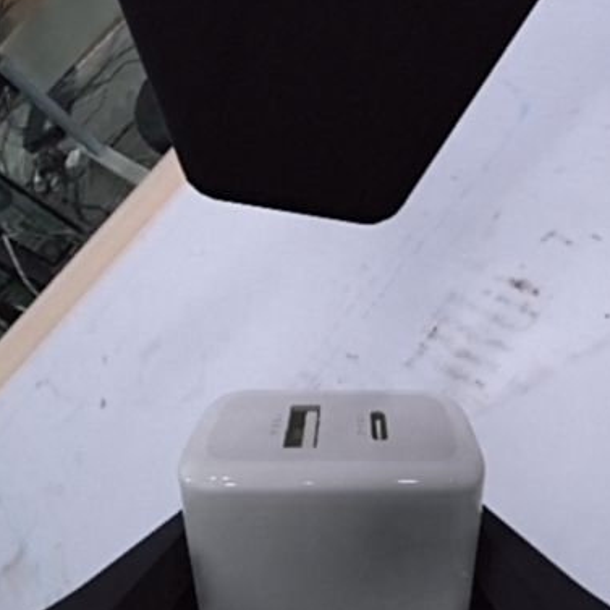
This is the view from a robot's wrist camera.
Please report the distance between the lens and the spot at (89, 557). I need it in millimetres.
276 millimetres
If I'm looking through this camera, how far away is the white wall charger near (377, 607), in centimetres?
7.3 centimetres
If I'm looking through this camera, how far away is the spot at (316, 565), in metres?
0.071 metres
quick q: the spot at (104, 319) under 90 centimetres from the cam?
yes
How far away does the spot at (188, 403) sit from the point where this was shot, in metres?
0.295 metres
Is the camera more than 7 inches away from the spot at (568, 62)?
yes
